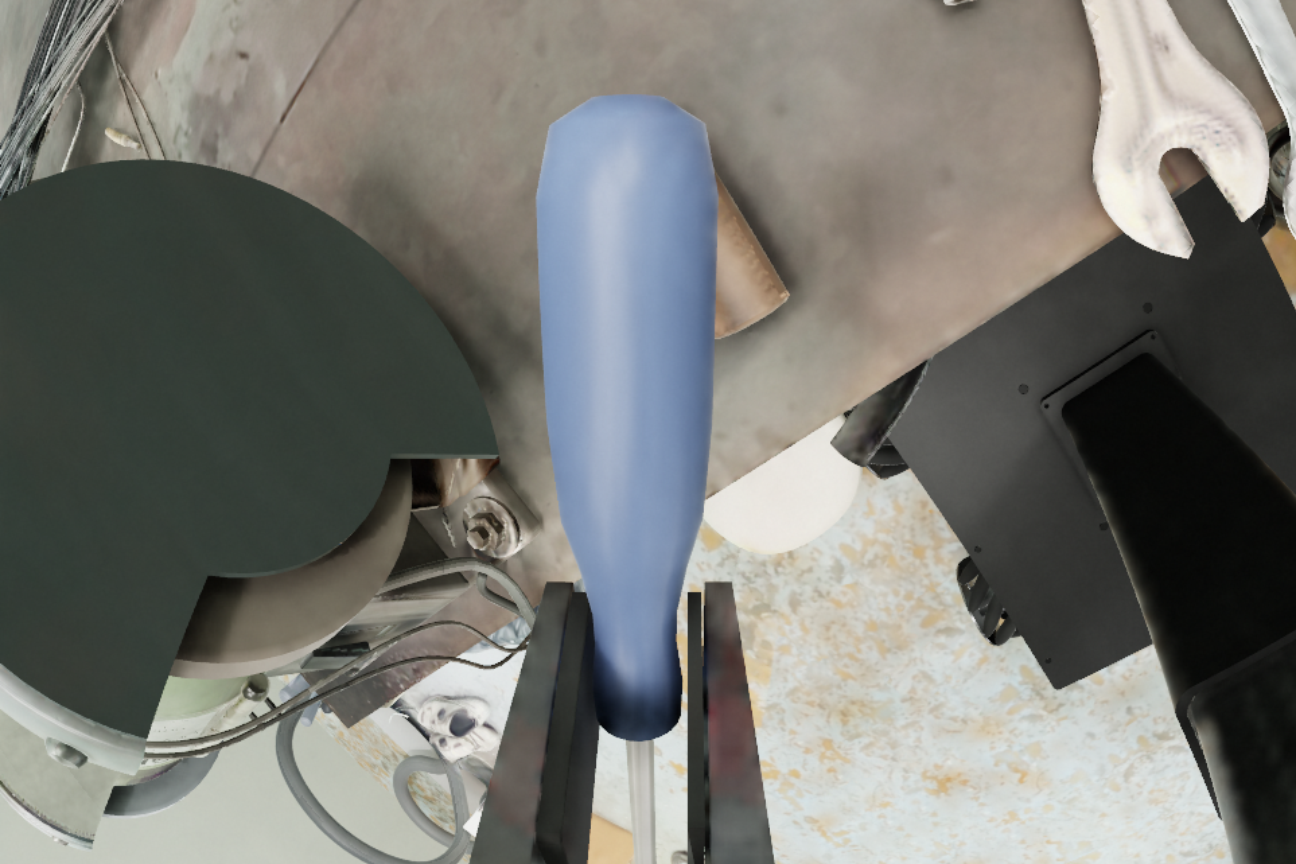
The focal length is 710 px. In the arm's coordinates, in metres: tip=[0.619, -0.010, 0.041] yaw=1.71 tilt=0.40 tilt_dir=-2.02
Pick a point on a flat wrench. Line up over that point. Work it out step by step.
Flat wrench: at (1179, 102)
Where the gripper would land: (775, 434)
Error right in the image ≈ 0.097 m
Error up in the image ≈ 0.099 m
Image right, in the arm's axes = (cos(yaw), sin(yaw)) = (cos(1.71), sin(1.71)) = (-0.139, 0.990)
Image up, in the arm's axes = (-sin(yaw), cos(yaw)) = (-0.990, -0.139)
Move = error right × image right + error up × image up = 0.097 × (-0.139, 0.990) + 0.099 × (-0.990, -0.139) = (-0.111, 0.082) m
New position = tip + move = (0.619, -0.010) + (-0.111, 0.082) = (0.508, 0.072) m
Distance to move = √((-0.111)² + 0.082²) = 0.138 m
Lined up before the move (within 0.02 m)? 0.138 ≥ 0.02, so no
